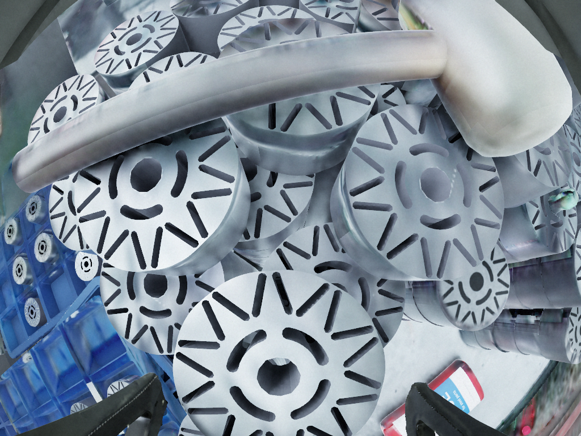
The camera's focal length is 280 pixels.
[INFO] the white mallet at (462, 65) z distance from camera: 7.4 cm
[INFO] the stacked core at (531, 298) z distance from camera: 19.2 cm
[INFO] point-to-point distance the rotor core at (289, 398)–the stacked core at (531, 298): 25.5 cm
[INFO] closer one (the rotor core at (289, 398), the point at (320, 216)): The rotor core at (289, 398)
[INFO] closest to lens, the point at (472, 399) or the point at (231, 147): The point at (231, 147)
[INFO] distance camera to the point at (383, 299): 13.0 cm
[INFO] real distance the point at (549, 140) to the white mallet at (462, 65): 10.0 cm
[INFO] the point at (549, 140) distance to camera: 11.1 cm
